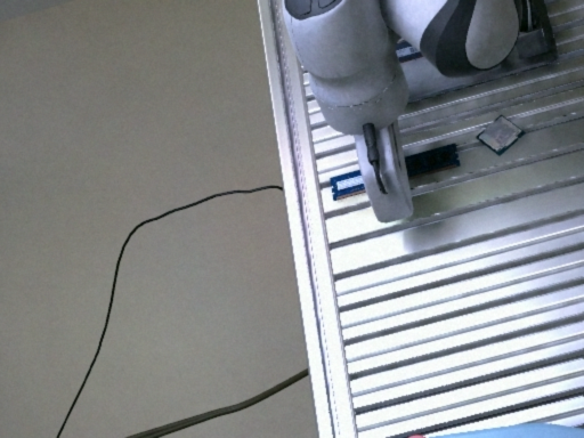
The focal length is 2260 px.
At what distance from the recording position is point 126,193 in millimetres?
3464

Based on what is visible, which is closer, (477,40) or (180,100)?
(477,40)

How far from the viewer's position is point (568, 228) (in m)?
2.19

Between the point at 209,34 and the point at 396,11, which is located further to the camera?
the point at 209,34

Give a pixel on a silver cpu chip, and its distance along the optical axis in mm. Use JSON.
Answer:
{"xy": [493, 138], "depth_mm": 2274}

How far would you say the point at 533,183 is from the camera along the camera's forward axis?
87.92 inches

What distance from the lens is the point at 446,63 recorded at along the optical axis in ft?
6.76

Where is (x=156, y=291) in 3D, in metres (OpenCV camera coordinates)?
(-0.199, 0.107, 3.333)

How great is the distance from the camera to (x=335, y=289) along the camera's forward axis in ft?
7.31

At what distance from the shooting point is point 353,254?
7.365ft

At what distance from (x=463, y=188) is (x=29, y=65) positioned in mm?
1571

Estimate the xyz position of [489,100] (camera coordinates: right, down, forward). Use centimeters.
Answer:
(20.2, -12.1, 231.1)

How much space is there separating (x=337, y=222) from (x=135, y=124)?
1.31 meters

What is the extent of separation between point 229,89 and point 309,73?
4.582 ft

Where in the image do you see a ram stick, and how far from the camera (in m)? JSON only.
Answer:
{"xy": [446, 161], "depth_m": 2.277}

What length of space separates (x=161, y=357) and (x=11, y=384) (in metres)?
0.23

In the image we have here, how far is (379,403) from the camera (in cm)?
213.4

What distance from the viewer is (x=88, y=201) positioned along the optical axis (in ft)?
11.41

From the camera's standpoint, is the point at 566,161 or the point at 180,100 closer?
the point at 566,161
